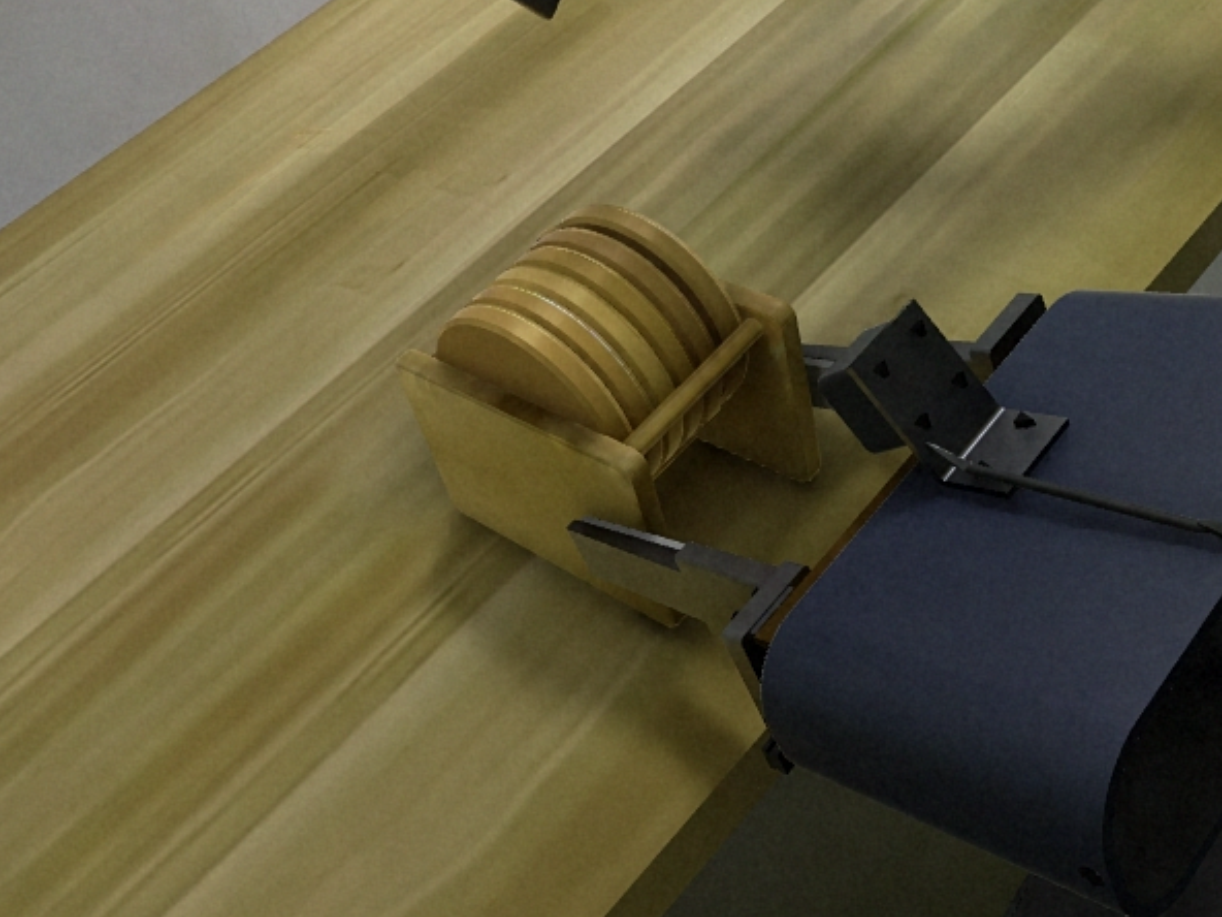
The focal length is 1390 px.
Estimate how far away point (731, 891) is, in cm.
114.6
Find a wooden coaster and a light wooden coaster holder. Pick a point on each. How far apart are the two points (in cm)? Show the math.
Wooden coaster: pixel (531, 279), depth ≈ 40.4 cm
Light wooden coaster holder: pixel (508, 478), depth ≈ 43.5 cm
Gap across the image ≈ 5.9 cm
Depth gap = 43.5 - 40.4 = 3.1 cm
Total distance = √(gap across the image² + depth gap²) = √(5.9² + 3.1²) = 6.7 cm
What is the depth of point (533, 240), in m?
0.595
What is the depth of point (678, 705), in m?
0.403
